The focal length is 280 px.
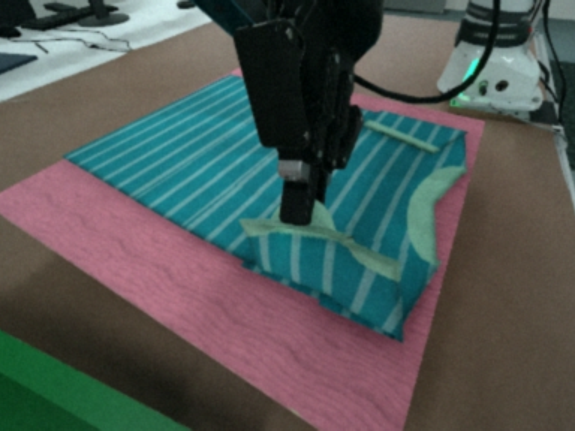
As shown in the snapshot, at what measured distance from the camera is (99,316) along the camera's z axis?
1.125 ft

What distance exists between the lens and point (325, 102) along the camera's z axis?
0.16m

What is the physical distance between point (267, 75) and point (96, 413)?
0.854 feet

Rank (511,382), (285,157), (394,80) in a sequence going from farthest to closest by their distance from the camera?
(394,80)
(511,382)
(285,157)

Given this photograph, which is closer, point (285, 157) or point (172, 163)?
point (285, 157)

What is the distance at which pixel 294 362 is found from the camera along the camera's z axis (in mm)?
195

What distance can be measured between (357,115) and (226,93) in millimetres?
341

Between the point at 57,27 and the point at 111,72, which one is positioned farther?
the point at 57,27

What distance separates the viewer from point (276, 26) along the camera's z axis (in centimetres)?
12.3

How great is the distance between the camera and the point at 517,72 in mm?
516

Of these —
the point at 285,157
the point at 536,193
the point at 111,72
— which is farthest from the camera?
the point at 111,72

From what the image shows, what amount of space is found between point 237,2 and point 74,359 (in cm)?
36.6

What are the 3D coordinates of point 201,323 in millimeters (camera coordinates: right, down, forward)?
(-64, 83, 223)

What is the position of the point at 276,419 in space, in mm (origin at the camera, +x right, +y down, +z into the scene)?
(-8, 183, 253)

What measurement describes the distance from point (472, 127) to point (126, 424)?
0.49 meters

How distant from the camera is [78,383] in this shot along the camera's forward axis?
9.29 inches

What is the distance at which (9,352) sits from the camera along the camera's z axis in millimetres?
260

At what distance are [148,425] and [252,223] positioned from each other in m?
0.16

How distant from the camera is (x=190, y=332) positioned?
219mm

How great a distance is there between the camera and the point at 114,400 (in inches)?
8.84

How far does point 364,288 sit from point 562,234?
37.5 cm

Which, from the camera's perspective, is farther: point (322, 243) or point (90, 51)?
point (90, 51)

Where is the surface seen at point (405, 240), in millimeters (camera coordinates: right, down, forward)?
(111, 23, 249)
